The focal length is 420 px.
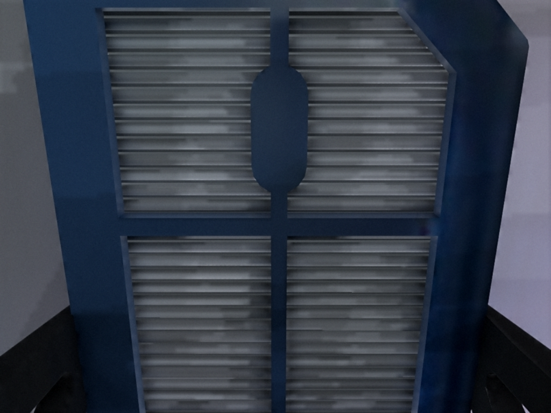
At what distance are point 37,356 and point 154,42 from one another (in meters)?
0.060

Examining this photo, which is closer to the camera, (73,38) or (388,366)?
(73,38)

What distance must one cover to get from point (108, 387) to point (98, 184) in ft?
0.152

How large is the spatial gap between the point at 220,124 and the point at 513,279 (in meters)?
0.163

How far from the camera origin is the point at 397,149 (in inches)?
3.24

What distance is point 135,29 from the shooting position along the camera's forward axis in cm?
7.6

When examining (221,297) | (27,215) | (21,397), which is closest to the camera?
(21,397)

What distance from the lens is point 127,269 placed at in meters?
0.087

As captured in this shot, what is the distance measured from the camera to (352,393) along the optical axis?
99 mm

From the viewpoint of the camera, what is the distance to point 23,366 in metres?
0.071

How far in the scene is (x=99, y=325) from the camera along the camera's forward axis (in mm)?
88

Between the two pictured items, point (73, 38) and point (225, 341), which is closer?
point (73, 38)

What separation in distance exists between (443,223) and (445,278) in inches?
0.46

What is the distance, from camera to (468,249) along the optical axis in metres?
0.084

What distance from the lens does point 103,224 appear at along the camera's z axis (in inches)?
3.23

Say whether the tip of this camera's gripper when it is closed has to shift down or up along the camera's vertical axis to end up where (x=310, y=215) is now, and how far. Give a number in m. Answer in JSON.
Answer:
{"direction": "up", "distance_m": 0.025}

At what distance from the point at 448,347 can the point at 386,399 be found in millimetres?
22

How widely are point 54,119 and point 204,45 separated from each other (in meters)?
0.030

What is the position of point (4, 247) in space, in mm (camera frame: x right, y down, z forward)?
(-112, 17, 174)

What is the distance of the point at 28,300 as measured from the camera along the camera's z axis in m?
0.181

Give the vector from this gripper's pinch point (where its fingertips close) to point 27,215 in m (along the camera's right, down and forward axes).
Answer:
(-0.102, -0.023, 0.072)

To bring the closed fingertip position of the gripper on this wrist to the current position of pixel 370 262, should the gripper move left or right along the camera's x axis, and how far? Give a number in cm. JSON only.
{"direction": "right", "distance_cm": 1.9}

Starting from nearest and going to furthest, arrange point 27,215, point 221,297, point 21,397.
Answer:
point 21,397, point 221,297, point 27,215

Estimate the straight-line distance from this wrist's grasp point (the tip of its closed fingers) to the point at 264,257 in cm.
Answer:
1.9

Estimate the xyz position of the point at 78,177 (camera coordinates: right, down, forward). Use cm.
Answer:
(-3.7, -0.5, 7.9)

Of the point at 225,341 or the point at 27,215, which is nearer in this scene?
the point at 225,341

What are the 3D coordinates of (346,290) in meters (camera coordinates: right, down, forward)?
(0.015, 0.018, 0.091)
